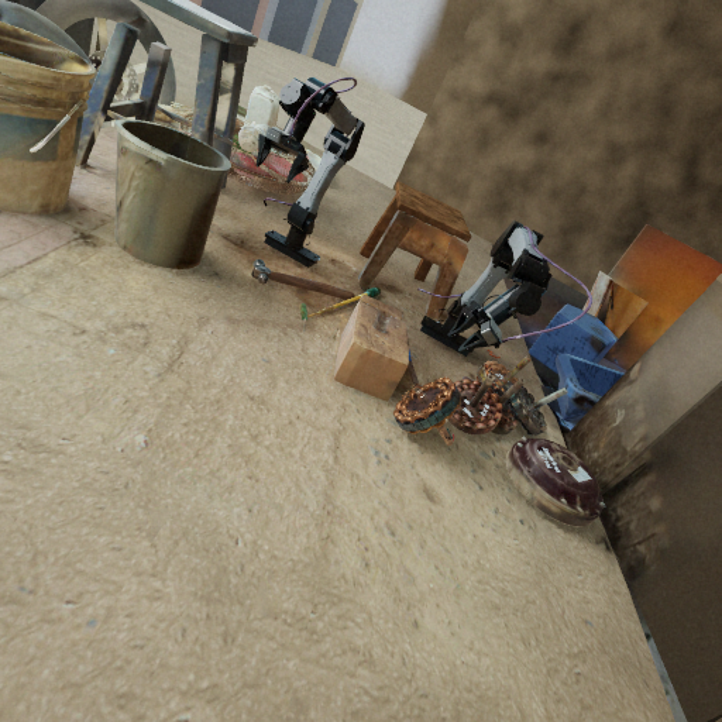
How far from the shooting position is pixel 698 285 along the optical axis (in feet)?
7.189

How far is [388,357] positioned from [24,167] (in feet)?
3.223

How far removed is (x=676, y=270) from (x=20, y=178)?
2.414 m

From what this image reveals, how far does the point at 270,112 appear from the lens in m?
2.106

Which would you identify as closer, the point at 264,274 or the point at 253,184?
the point at 264,274

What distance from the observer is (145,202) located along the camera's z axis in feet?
4.093

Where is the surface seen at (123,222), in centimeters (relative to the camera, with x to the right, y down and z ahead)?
(-61.5, -35.9, 129.4)

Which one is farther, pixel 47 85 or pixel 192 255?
pixel 192 255

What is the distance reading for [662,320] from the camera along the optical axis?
2.290 metres

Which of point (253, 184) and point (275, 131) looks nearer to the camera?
point (275, 131)

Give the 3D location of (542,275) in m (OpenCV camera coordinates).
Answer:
(0.425, -0.200, 1.174)

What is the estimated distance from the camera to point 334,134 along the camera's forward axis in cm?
159.0

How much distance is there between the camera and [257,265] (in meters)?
1.523

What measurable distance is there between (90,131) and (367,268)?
3.229 ft

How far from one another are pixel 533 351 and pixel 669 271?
30.81 inches

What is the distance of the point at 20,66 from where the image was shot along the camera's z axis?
106.7 centimetres

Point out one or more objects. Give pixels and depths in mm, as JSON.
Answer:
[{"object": "brown copper stator", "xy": [481, 411], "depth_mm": 1340}, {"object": "small wooden stool", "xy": [419, 236], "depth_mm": 1729}, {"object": "grimy grey-brown bucket", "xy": [158, 202], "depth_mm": 1248}, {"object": "ball peen hammer", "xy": [260, 268], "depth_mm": 1517}, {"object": "furniture", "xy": [217, 85], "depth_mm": 1555}, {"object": "maroon fan motor housing", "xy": [550, 492], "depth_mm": 1150}]

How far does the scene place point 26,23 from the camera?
173.3 cm
